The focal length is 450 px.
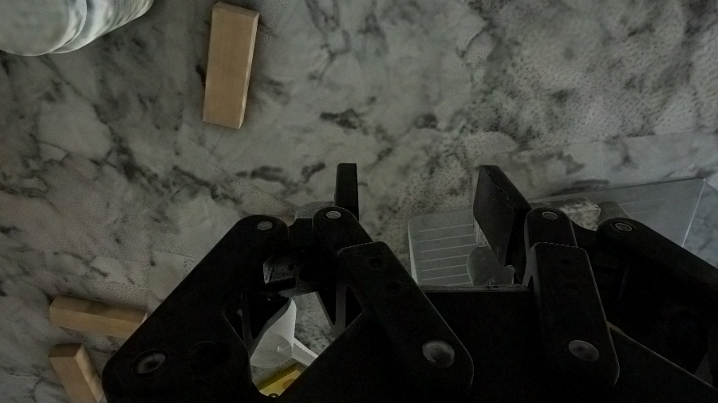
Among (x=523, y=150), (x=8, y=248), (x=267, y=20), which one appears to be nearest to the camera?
(x=267, y=20)

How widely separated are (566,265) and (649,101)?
0.951 ft

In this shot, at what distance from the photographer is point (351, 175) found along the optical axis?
6.01 inches

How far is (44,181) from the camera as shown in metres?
0.340

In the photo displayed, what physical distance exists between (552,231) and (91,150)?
325mm

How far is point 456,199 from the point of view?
361mm

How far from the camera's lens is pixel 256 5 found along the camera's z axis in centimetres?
27.7

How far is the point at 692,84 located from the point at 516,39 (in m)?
0.138

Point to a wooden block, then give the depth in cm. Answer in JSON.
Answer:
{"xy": [222, 82], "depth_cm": 28.7}

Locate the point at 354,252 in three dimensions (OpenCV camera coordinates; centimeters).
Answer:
(-0.1, 1.1, 10.0)

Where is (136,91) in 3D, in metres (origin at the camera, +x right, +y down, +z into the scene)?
(-0.150, -0.075, 0.304)

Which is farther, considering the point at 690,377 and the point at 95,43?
the point at 95,43

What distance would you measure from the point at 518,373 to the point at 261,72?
26.6cm

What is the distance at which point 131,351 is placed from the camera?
7.9 cm

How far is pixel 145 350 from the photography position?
79mm

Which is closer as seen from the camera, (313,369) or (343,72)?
(313,369)

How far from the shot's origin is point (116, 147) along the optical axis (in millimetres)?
327

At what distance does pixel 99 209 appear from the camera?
0.355 meters
